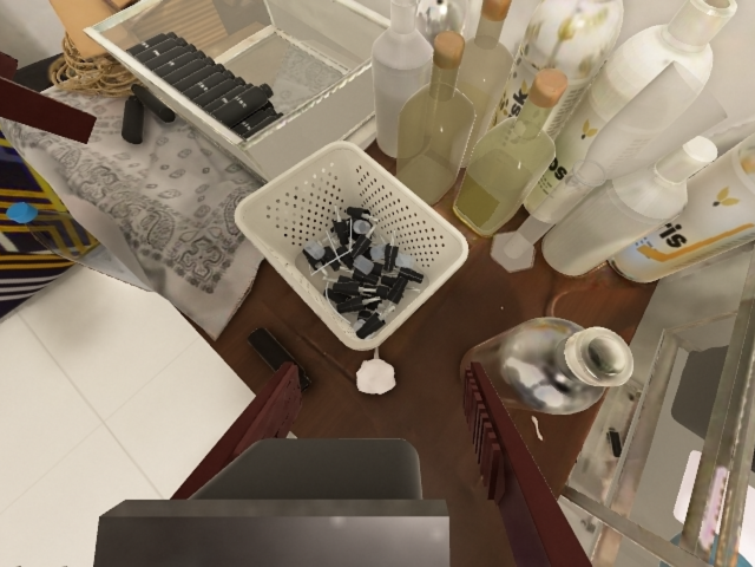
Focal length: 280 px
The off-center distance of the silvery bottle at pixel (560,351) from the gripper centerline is 107 millimetres right.
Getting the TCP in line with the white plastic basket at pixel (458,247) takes 63 millimetres right and 30 millimetres up.
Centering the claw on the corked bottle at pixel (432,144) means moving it 40 millimetres right and 135 millimetres up.
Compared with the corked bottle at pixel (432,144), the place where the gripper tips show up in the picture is lower.
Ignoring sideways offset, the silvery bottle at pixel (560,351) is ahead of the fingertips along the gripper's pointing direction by 49 millimetres.
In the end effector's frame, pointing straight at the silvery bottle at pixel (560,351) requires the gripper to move down.
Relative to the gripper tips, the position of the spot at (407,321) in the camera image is higher.
